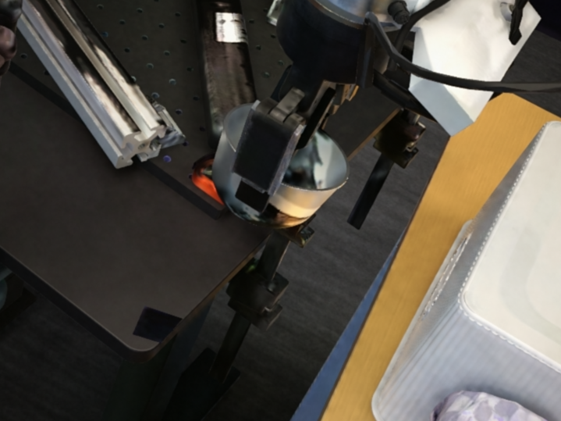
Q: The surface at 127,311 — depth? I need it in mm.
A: Maybe 798 mm.
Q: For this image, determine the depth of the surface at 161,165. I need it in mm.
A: 882 mm or so.
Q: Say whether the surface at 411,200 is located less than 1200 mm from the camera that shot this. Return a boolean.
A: false
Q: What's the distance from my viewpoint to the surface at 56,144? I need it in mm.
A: It's roughly 880 mm from the lens.
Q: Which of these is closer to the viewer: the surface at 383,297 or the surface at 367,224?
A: Looks like the surface at 383,297.
